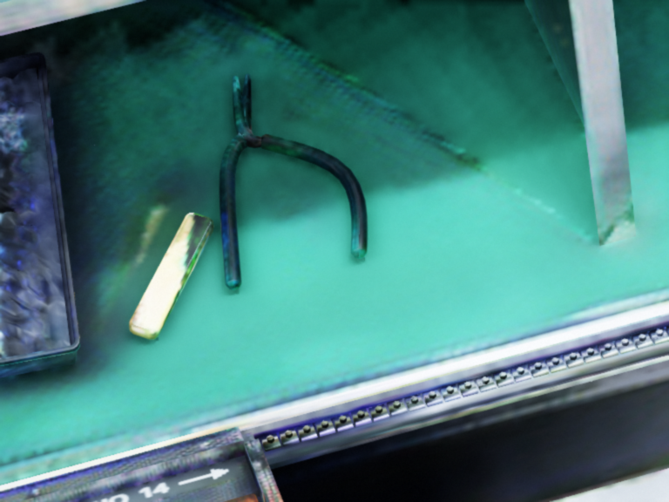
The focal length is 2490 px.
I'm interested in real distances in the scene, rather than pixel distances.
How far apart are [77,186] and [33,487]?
0.630ft

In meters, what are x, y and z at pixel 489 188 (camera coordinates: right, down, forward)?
(0.083, -0.033, 1.322)

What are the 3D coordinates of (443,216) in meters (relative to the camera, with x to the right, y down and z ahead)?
(0.058, -0.018, 1.312)

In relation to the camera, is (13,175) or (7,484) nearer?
(7,484)

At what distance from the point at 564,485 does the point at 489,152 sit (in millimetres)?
182

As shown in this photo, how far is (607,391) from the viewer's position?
4.232 ft

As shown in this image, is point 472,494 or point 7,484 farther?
point 472,494

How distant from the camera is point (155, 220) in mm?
1311

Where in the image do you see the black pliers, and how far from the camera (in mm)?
(239,106), 1345 mm

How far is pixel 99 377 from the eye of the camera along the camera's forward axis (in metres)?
1.25

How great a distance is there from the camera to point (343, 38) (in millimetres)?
1382

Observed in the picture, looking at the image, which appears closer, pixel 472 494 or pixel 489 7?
pixel 472 494

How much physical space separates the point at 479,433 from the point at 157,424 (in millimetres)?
168

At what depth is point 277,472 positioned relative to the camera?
4.117 feet

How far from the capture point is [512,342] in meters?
1.27

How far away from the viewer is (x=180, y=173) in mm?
1329

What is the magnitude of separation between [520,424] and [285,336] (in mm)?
131

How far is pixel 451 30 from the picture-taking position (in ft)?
4.54
